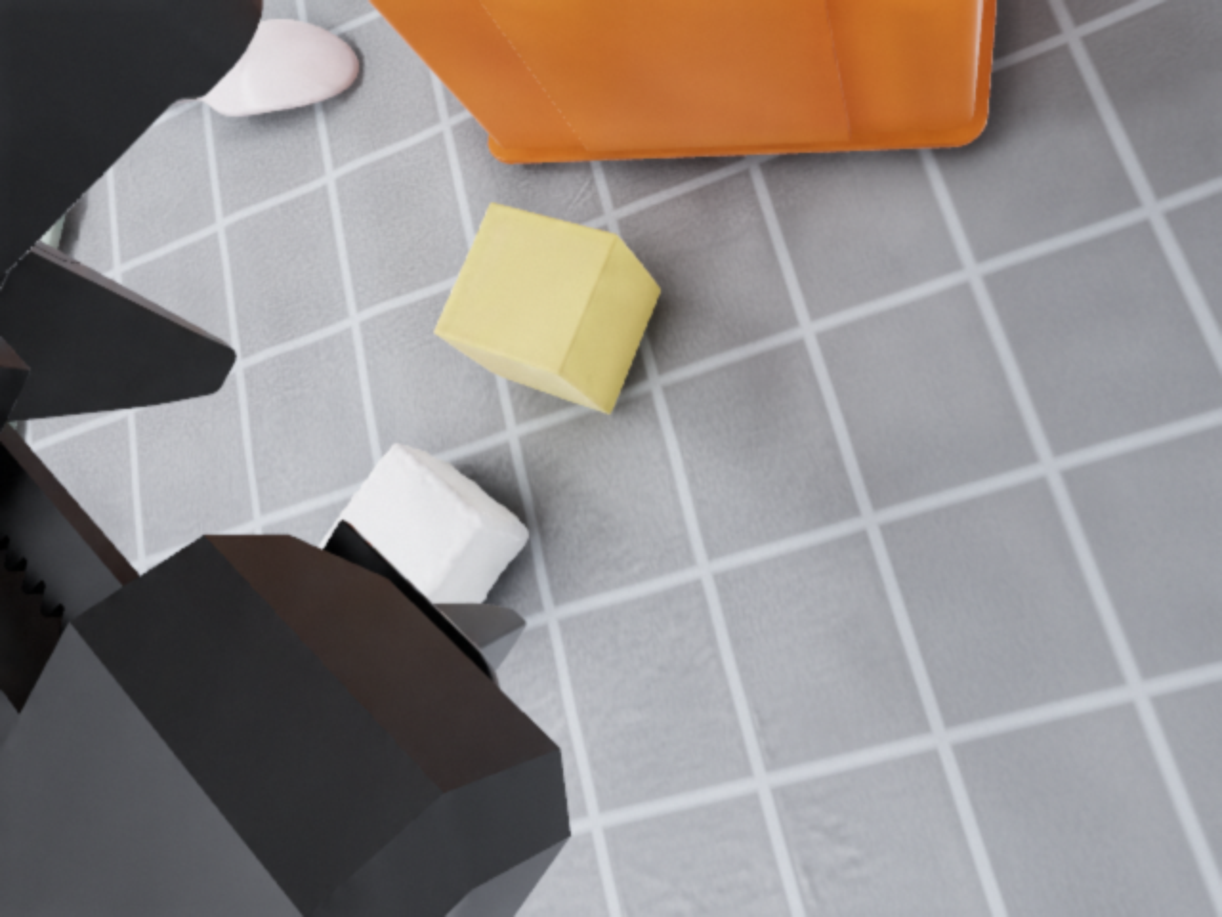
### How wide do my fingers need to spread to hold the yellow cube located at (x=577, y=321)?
About 0.047 m across.

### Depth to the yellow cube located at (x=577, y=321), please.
Its depth is about 0.224 m.

